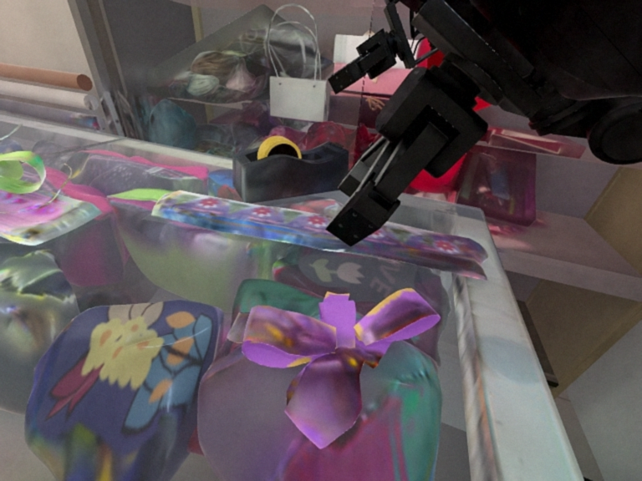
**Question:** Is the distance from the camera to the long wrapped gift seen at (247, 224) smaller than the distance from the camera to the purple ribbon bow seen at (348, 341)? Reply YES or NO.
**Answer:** NO

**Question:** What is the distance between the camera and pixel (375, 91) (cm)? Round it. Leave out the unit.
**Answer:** 83

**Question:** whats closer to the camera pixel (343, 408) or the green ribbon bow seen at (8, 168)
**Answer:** pixel (343, 408)

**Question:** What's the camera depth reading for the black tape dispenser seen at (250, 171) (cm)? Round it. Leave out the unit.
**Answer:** 30

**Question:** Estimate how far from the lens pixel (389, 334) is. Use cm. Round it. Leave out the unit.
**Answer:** 13

